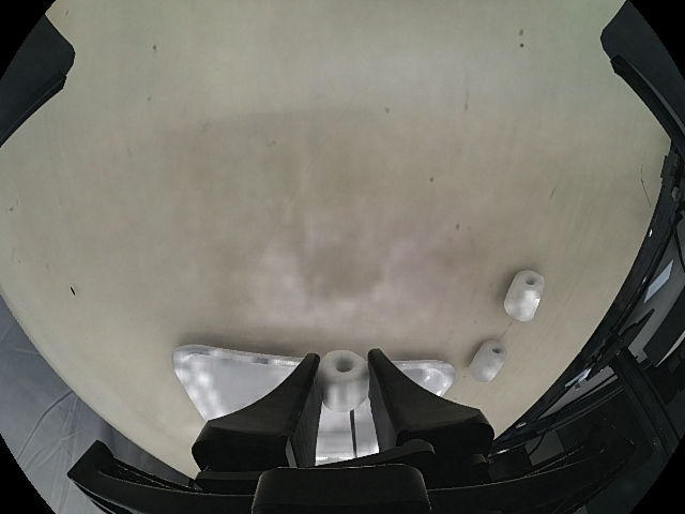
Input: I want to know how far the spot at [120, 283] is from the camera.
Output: 12.0 centimetres
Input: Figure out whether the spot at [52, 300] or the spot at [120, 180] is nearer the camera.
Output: the spot at [120, 180]
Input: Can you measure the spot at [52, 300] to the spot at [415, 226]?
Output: 28.4 centimetres
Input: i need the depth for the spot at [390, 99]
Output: 8.4 centimetres
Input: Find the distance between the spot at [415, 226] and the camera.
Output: 11.2 centimetres
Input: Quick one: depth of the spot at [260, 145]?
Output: 9.0 centimetres
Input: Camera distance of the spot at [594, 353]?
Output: 26.2 centimetres
